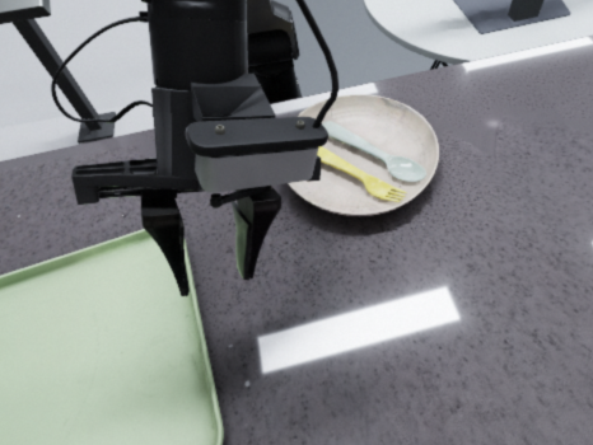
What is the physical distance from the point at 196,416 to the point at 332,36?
1.934m

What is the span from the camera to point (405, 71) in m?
1.803

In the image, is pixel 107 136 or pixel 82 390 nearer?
pixel 82 390

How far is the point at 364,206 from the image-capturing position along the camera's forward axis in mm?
498

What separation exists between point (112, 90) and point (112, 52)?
12.2 centimetres

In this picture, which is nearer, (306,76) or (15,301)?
(15,301)

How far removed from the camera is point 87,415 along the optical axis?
1.397 ft

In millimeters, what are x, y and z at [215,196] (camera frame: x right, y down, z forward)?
(-50, -17, 275)

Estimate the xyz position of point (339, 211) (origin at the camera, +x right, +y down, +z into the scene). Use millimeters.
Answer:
(48, -12, 471)

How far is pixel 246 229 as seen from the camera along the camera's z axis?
31.1 centimetres

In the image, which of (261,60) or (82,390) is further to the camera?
(261,60)

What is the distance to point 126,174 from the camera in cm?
26.9

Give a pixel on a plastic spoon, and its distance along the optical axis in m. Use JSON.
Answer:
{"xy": [406, 168], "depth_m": 0.516}

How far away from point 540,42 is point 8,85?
3.509 feet

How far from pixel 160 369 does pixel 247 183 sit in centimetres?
28.0

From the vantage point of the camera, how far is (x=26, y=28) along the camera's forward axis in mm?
603

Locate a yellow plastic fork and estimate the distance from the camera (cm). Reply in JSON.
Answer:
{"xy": [379, 187], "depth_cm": 50.7}

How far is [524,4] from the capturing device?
83.8 centimetres

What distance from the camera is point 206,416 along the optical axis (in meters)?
0.409
